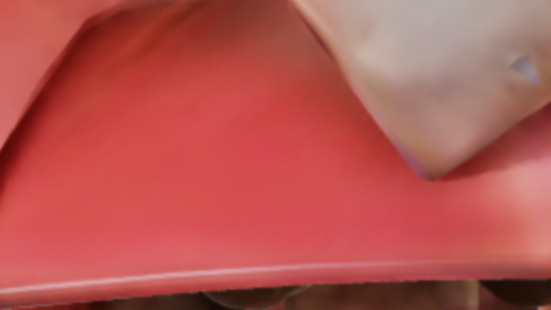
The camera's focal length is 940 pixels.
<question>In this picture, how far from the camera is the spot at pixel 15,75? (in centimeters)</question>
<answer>Around 9.9 cm</answer>
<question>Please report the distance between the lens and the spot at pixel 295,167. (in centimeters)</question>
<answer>Around 9.2 cm</answer>
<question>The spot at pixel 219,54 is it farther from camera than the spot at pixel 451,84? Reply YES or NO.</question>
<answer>YES</answer>
